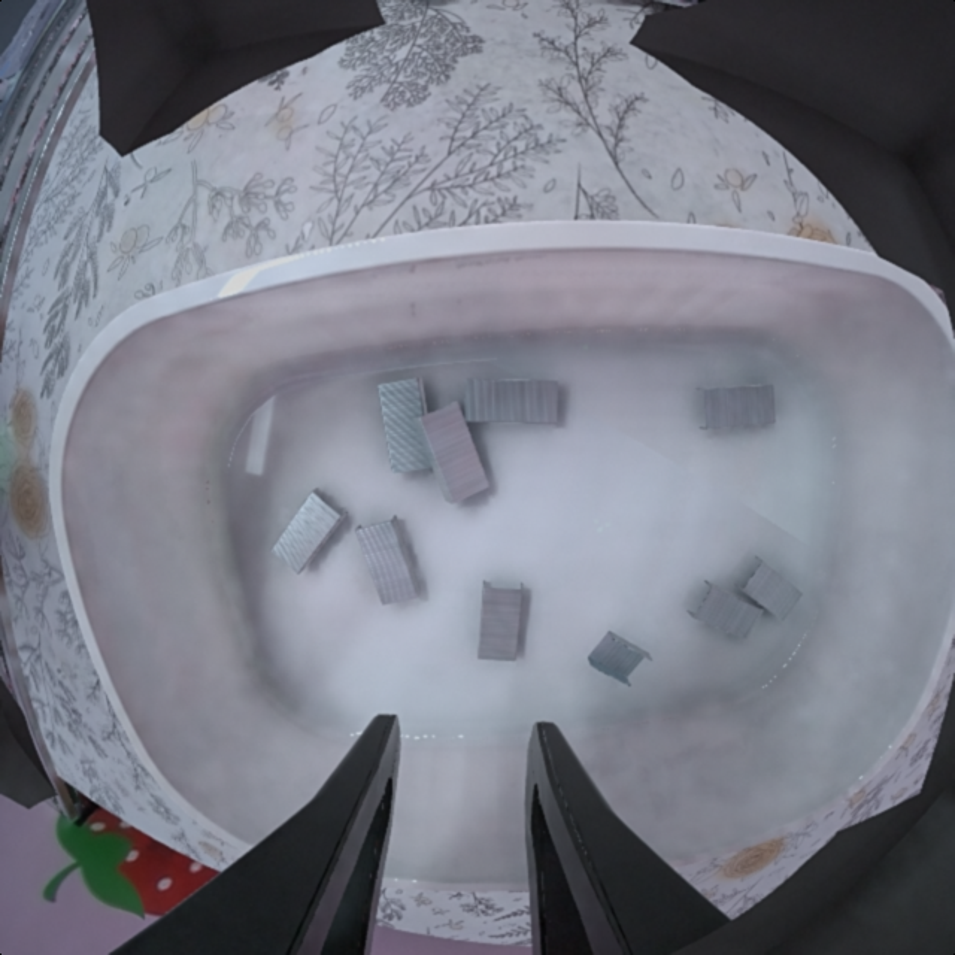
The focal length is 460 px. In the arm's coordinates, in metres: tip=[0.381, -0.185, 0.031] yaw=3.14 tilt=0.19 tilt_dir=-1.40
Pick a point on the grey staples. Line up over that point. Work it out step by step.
Grey staples: at (500, 633)
Where the gripper would land: (475, 622)
Offset right in the image ≈ 0.008 m
Offset up in the image ≈ 0.000 m
Image right, in the arm's axes = (cos(yaw), sin(yaw)) = (cos(3.14), sin(3.14)) = (-1.000, 0.002)
Image up, in the arm's axes = (-sin(yaw), cos(yaw)) = (-0.002, -1.000)
Move = offset right × image right + offset up × image up = 0.008 × (-1.000, 0.002) + 0.000 × (-0.002, -1.000) = (-0.008, 0.000) m
Goal = tip + move = (0.381, -0.185) + (-0.008, 0.000) = (0.373, -0.185) m
Length of the move = √((-0.008)² + 0.000²) = 0.008 m
Lined up before moving (within 0.02 m)? 0.008 < 0.02, so yes
